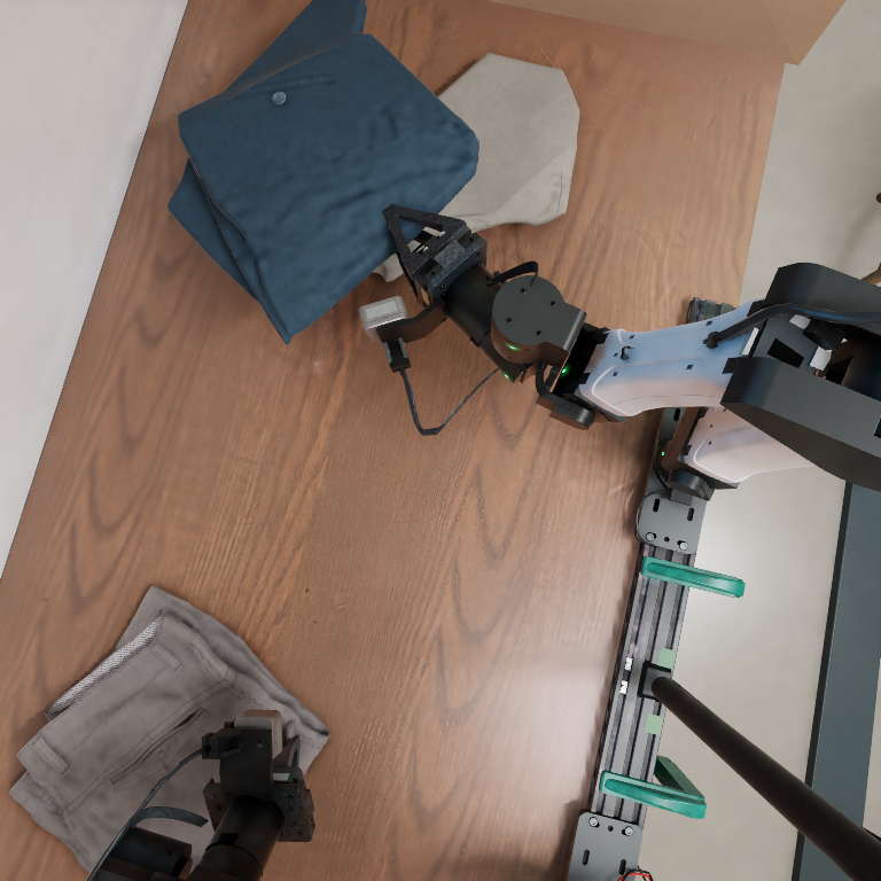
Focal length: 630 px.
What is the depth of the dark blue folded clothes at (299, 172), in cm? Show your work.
True size: about 27.6 cm
Opposite edges: (206, 252), (414, 75)
Apparent size = sqrt((414 - 206)^2 + (252 - 75)^2) = 273 px
Depth = focal length * true size / apparent size = 630 * 27.6 / 273 = 63.7 cm
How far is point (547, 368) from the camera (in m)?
0.784
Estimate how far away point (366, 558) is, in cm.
76.2
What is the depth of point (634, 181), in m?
0.812
